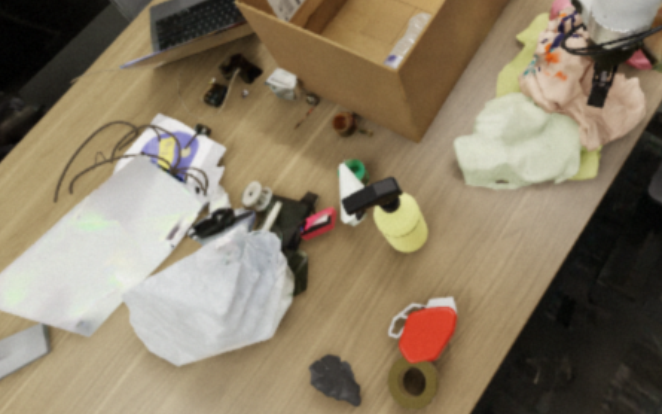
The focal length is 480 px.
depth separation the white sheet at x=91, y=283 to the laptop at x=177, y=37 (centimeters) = 21.1
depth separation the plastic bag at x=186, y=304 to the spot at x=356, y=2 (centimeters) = 35.2
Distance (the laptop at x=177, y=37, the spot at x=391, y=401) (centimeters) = 99.1
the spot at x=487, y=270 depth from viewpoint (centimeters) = 84.9
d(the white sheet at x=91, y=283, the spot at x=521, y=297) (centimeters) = 83.0
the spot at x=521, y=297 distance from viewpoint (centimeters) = 81.8
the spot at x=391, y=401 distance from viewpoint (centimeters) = 83.5
